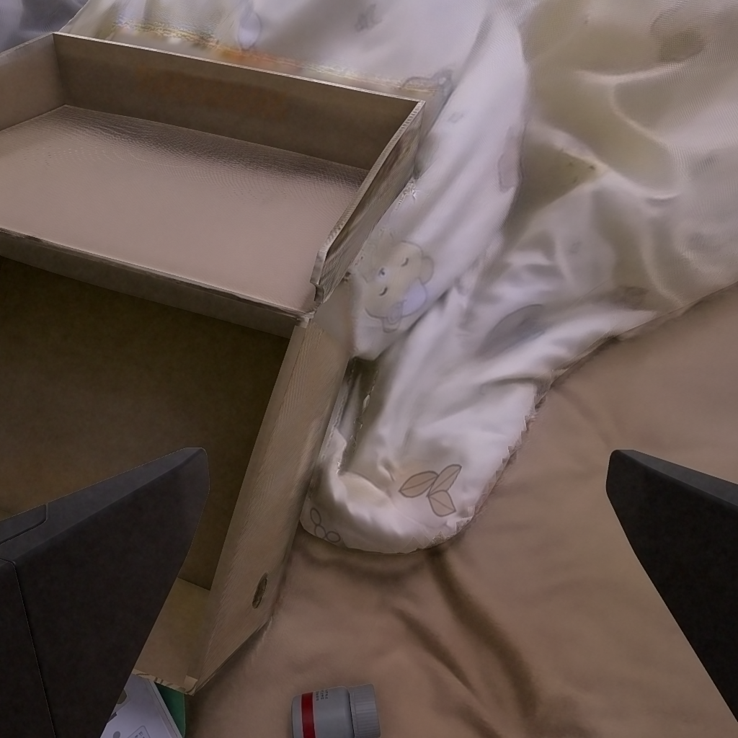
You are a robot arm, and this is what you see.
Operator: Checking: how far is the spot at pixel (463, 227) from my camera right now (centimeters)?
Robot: 34.6
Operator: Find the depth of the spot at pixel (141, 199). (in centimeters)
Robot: 29.7
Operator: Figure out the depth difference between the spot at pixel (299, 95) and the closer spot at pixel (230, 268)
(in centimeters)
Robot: 9.1
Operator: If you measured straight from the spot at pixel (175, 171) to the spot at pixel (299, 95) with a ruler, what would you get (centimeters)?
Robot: 10.3
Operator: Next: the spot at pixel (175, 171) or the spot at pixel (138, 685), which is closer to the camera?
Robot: spot at pixel (138, 685)
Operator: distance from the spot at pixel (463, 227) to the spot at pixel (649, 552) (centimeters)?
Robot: 28.6
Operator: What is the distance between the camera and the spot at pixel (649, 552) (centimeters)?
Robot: 9.2
